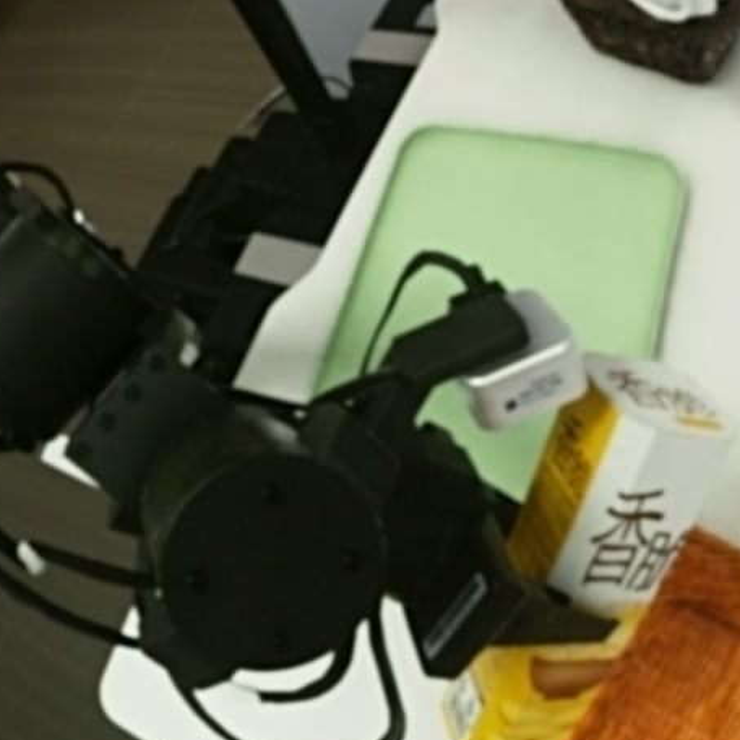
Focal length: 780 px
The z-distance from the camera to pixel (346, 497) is 7.2 inches.
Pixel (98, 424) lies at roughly 8.3 inches from the camera.
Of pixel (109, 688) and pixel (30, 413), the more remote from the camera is pixel (109, 688).
